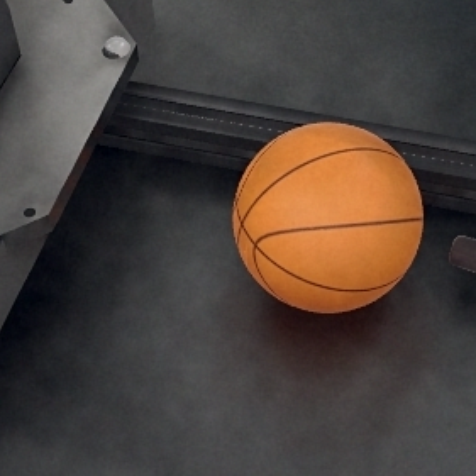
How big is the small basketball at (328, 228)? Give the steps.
Physical span ≈ 6.2 cm
Opposite edges: (328, 122), (328, 312)
Span in the image = 312 − 122 = 190 px
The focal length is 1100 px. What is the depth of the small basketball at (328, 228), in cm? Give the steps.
Depth = focal length × physical span ÷ span in the image = 1100 × 6.2 ÷ 190 = 35.9 cm
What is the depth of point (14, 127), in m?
0.378
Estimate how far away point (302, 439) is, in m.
0.352
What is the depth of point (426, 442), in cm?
35.0
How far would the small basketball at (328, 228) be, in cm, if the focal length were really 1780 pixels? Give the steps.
Depth = focal length × physical span ÷ span in the image = 1780 × 6.2 ÷ 190 = 58.1 cm
